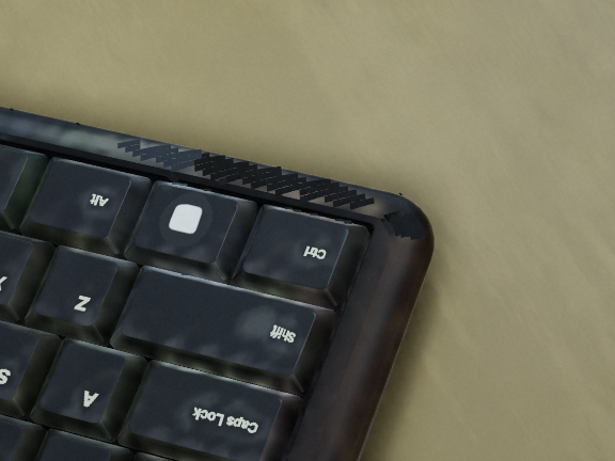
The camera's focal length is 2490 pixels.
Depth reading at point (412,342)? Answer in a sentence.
Its depth is about 490 millimeters.
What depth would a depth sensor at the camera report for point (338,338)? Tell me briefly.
Maybe 474 millimeters.
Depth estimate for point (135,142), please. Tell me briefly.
Approximately 506 millimeters.
